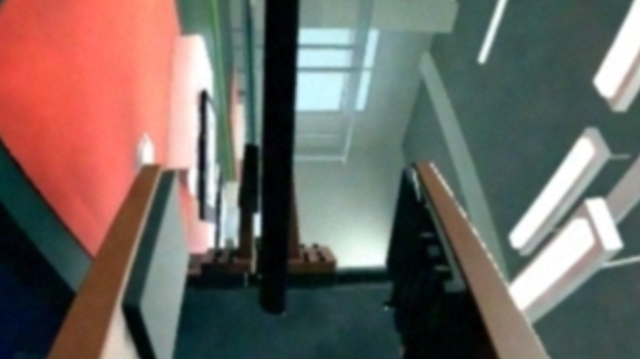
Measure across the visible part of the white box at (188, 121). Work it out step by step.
True span ≈ 20.1 cm
Endpoints: (185, 187), (194, 34)
Apparent span = √((194 − 185)² + (187 − 34)²) = 153 px
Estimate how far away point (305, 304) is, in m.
0.224
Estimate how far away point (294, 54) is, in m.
0.108
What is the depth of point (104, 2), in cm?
30.4
